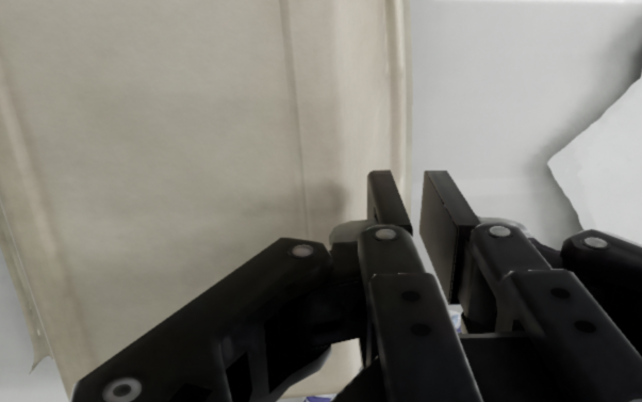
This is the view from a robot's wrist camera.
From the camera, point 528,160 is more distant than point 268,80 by 4.9 in.
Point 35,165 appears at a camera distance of 6.8 in.
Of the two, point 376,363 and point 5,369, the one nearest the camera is point 376,363.
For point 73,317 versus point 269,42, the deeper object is point 73,317.
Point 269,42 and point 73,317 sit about 4.5 in from each other.
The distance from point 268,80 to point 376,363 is 3.8 in.
